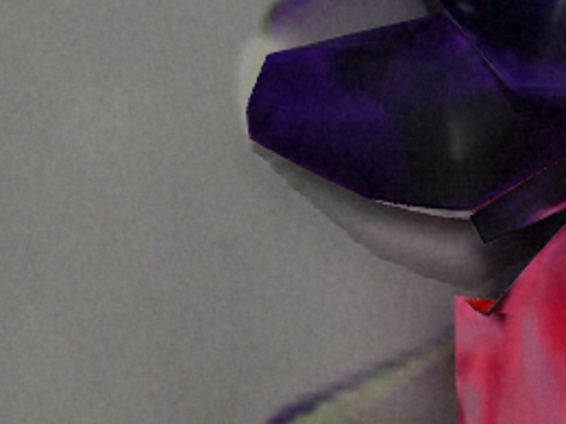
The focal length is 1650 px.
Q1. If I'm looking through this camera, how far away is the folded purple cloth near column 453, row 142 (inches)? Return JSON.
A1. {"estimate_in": 12.8}

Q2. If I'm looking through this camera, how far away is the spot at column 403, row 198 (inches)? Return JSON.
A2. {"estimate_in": 12.8}

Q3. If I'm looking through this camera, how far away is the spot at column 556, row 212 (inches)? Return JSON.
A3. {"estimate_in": 13.0}

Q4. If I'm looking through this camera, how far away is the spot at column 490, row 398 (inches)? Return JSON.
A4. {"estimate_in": 11.7}

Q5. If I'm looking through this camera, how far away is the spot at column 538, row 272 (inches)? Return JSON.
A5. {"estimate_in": 11.8}

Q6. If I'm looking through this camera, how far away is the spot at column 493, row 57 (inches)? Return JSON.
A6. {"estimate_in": 13.1}

